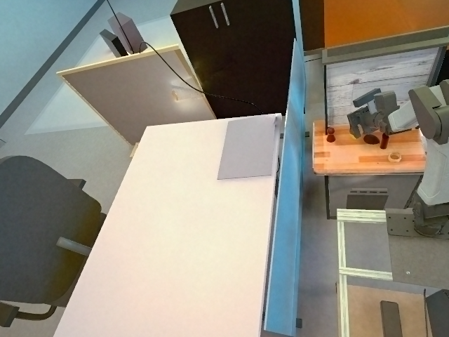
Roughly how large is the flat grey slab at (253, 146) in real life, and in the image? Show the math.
Physical size: about 21.2 cm
Endpoints: (223, 145), (273, 148)
Size in pixels = sqrt((273 - 223)^2 + (148 - 145)^2) = 50 px
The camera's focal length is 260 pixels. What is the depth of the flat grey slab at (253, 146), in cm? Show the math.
Depth = focal length * physical size / size in pixels = 260 * 21.2 / 50 = 110.2 cm
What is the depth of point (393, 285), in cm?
121.2
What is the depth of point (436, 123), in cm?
52.2
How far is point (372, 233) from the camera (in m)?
1.362
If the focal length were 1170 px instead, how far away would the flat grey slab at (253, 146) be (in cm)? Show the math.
Depth = focal length * physical size / size in pixels = 1170 * 21.2 / 50 = 496.1 cm
